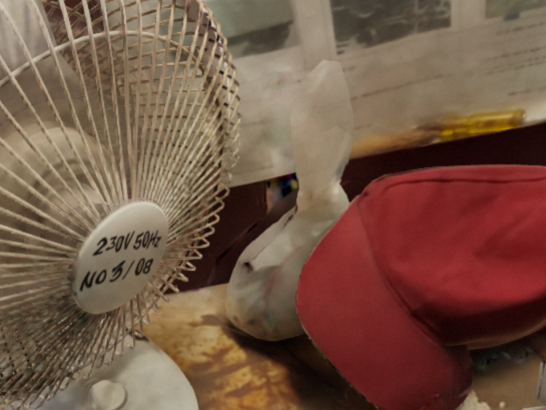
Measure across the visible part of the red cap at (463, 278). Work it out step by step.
Physical size ~ 16.0 cm
Edge pixels: (373, 180), (519, 338)
Apparent size = sqrt((519 - 373)**2 + (338 - 180)**2) = 215 px
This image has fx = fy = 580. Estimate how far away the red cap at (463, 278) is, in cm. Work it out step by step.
Depth = focal length * physical size / apparent size = 580 * 16.0 / 215 = 43.2 cm
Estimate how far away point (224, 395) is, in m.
0.49
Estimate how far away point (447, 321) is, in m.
0.41
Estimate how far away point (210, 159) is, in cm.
33.9
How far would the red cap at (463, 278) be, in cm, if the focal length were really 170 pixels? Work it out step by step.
Depth = focal length * physical size / apparent size = 170 * 16.0 / 215 = 12.7 cm
